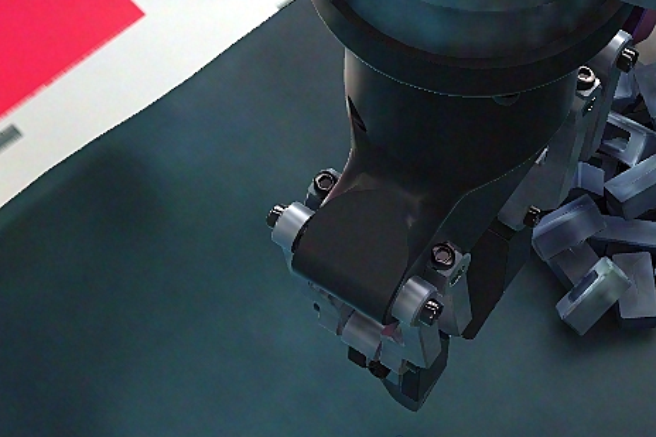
Next: overall length of the grey rectangular block at (602, 275).
a) 2.0 centimeters b) 1.0 centimeters
a) 2.0 centimeters
i need the depth for the grey rectangular block at (602, 275)
a) 90.4 centimeters b) 155.1 centimeters c) 52.7 centimeters d) 30.8 centimeters
a) 90.4 centimeters
